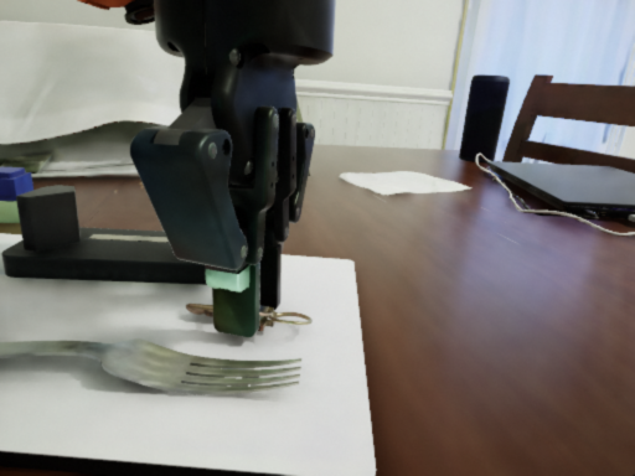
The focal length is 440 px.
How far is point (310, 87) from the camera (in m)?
1.59
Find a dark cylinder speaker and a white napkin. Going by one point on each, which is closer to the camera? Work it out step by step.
Dark cylinder speaker: at (492, 104), depth ≈ 91.5 cm
White napkin: at (403, 185), depth ≈ 65.6 cm
Depths: 65.6 < 91.5
Closer: white napkin
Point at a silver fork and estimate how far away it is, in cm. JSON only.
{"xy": [140, 361], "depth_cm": 18.5}
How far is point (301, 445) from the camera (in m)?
0.16
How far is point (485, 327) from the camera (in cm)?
26.2
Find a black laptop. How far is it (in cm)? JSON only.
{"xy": [599, 189], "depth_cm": 60.6}
